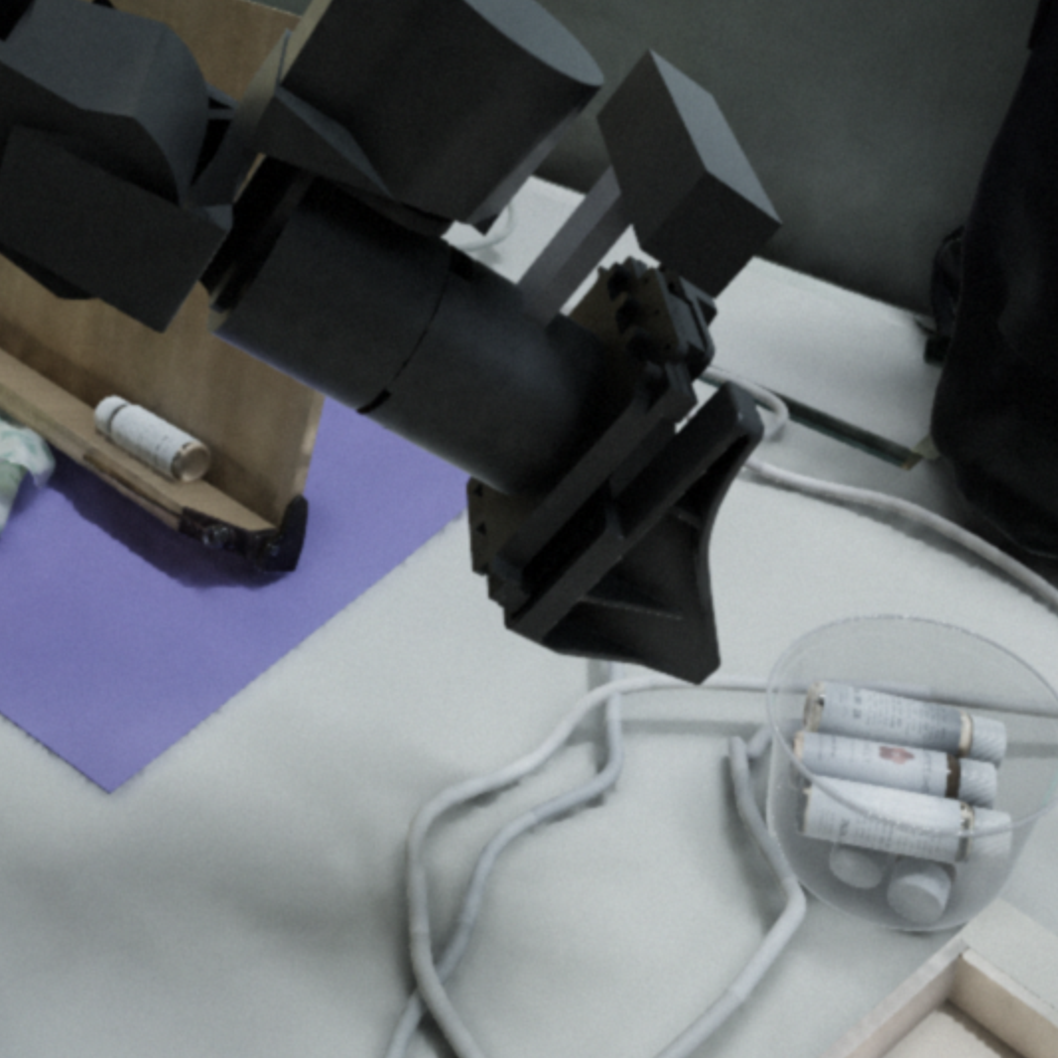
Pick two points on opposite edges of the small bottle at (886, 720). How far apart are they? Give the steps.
Actual span ~ 8.0 cm
Opposite edges: (804, 704), (1006, 744)
Apparent span = sqrt((1006 - 804)**2 + (744 - 704)**2) = 206 px
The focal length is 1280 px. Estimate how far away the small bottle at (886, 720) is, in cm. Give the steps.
Depth = focal length * actual span / apparent span = 1280 * 8.0 / 206 = 49.7 cm
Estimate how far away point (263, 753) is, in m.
0.58
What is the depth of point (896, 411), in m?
0.79
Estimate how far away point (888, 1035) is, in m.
0.45
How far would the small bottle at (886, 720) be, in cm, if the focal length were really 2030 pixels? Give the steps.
Depth = focal length * actual span / apparent span = 2030 * 8.0 / 206 = 78.8 cm
